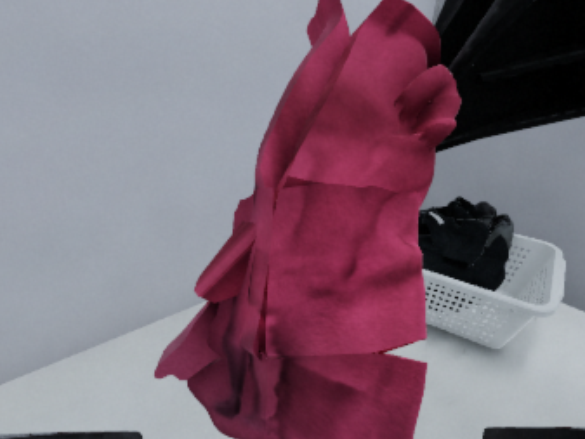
How far from the white plastic basket at <525, 306> is the spot at pixel <320, 66>? In metres, please.
0.474
How far from the spot at pixel <554, 248> is the spot at pixel <264, 431>? In metres, please.
0.679
How far from the spot at pixel <479, 115> is the spot at pixel <283, 285>? In metres, please.
0.111
